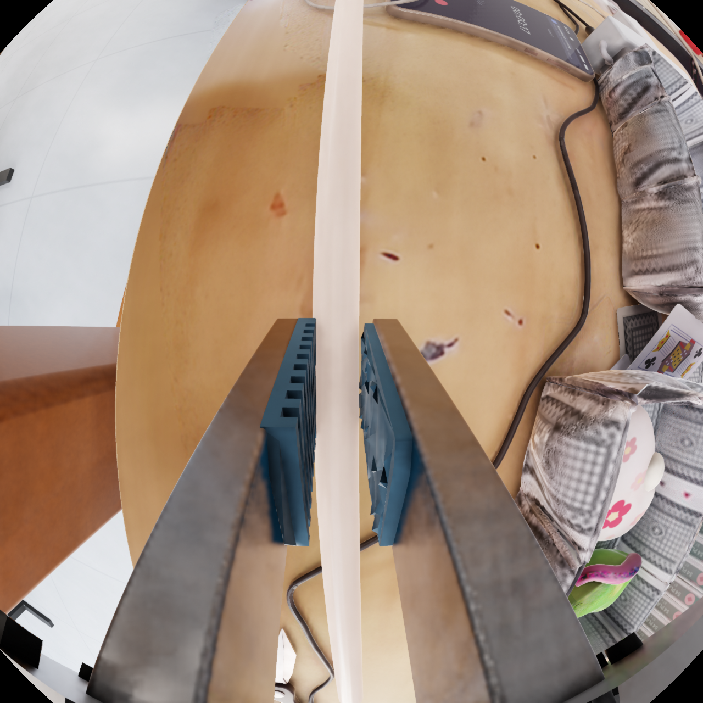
the black cord at (585, 239) left/right of gripper	Right.
the black cord at (585, 239) distance along gripper axis	7.1 cm.
distance, fingertips to the black phone at (501, 27)	25.3 cm.
